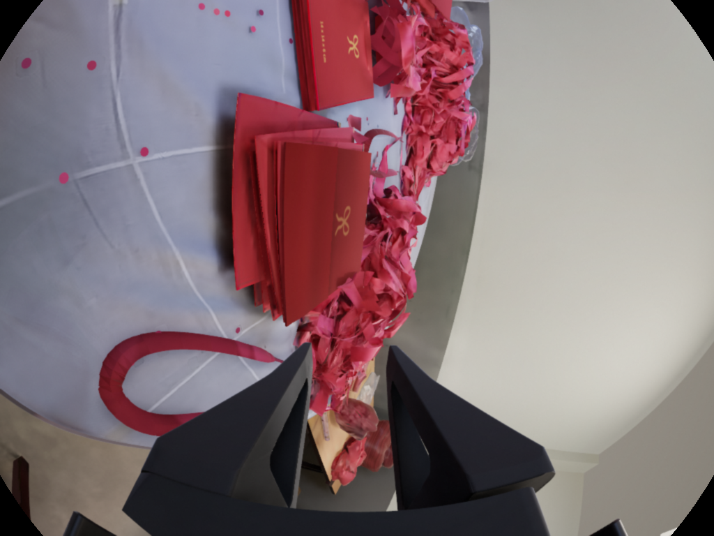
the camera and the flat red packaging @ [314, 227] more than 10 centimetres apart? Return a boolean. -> true
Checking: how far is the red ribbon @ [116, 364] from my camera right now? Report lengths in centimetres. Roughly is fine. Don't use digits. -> twelve centimetres
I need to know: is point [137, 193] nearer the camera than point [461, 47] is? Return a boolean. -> true
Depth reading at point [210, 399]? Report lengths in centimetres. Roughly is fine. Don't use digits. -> twenty-one centimetres
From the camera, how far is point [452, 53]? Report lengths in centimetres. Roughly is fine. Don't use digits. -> forty-six centimetres
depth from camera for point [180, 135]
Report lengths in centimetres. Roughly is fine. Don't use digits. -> fourteen centimetres
